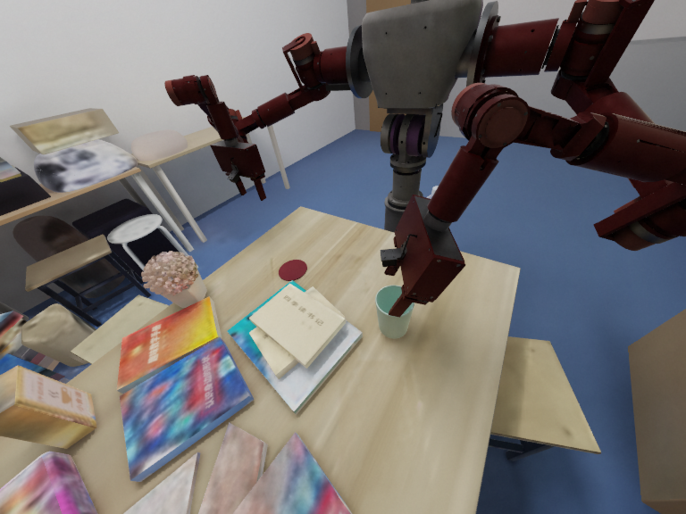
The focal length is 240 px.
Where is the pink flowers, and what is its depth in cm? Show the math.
Pixel: (176, 273)
Edges: (148, 261), (206, 292)
Size in the image = √((206 − 148)² + (292 − 261)²) = 66 px
True size ≈ 16.5 cm
Distance from the camera = focal length × true size / size in the image = 240 × 16.5 / 66 = 60.0 cm
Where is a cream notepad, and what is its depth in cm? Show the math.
Pixel: (299, 319)
Edges: (277, 344), (315, 299)
Size in the image = √((315 − 277)² + (344 − 299)²) = 59 px
True size ≈ 12.6 cm
Distance from the camera = focal length × true size / size in the image = 240 × 12.6 / 59 = 51.3 cm
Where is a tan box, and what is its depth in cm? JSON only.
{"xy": [20, 413], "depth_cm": 36.8}
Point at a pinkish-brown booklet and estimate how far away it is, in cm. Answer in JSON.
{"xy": [230, 465], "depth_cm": 38.2}
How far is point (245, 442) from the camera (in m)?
0.403
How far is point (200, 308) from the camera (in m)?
0.623
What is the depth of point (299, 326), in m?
0.514
